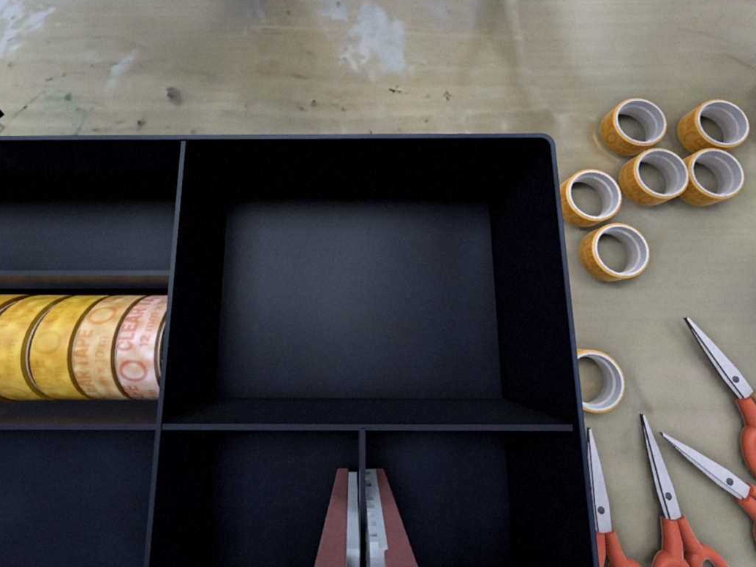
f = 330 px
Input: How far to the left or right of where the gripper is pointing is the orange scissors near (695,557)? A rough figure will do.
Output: 18 cm right.
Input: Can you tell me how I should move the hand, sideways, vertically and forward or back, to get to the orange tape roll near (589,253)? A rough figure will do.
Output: 14 cm right, 10 cm up, 8 cm forward.
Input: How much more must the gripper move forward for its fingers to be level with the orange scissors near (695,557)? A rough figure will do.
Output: 7 cm.
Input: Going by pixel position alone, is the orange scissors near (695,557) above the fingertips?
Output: No.
